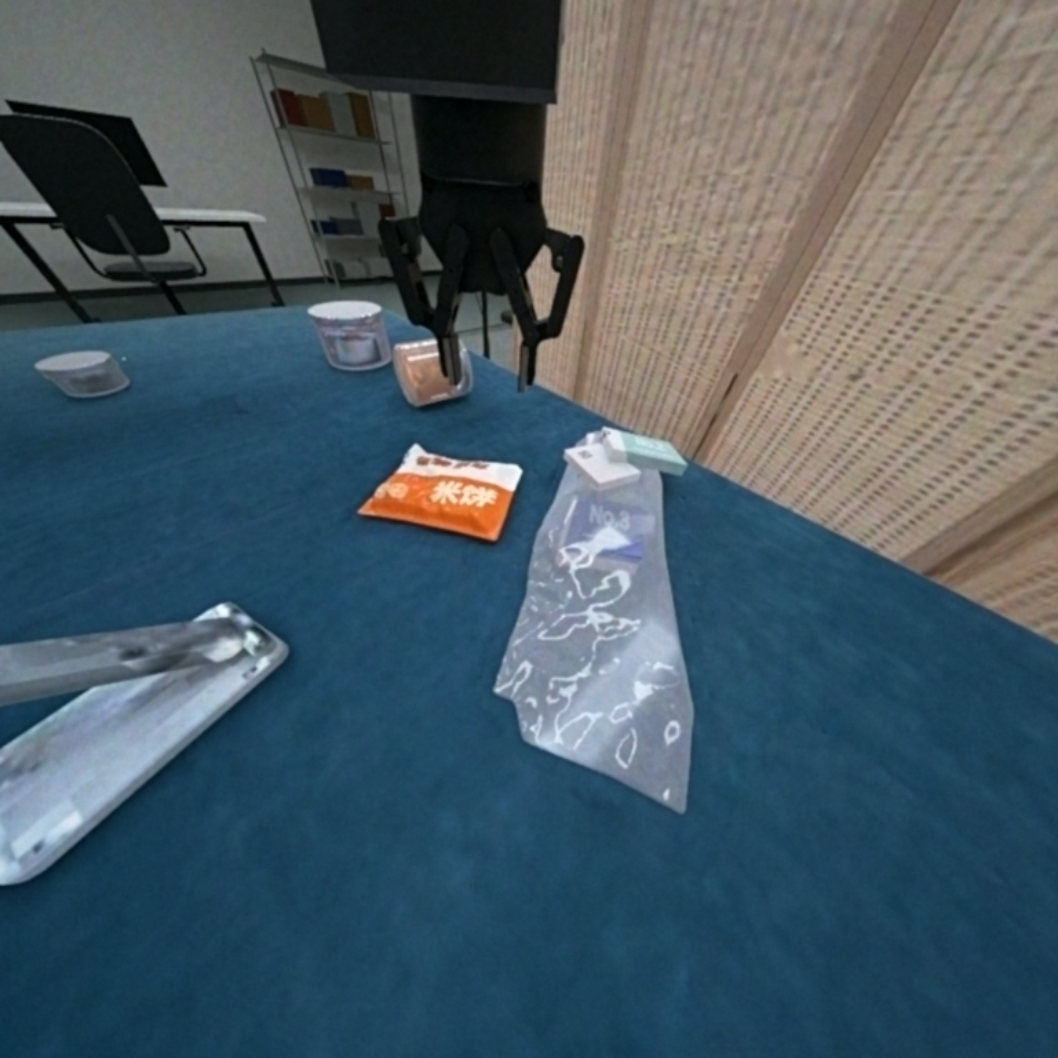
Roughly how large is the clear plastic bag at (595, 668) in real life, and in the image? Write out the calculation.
Physical size ≈ 18.6 cm
Edge pixels: (588, 767), (608, 487)
Apparent size = √((608 - 588)² + (767 - 487)²) = 281 px
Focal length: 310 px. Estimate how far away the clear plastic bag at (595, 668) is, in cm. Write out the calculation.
Depth = focal length × physical size / apparent size = 310 × 18.6 / 281 = 20.5 cm
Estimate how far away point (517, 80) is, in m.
0.118
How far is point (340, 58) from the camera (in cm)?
11.8
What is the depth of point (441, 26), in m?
0.112
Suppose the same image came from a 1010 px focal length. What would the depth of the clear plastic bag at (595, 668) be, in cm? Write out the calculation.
Depth = focal length × physical size / apparent size = 1010 × 18.6 / 281 = 66.9 cm
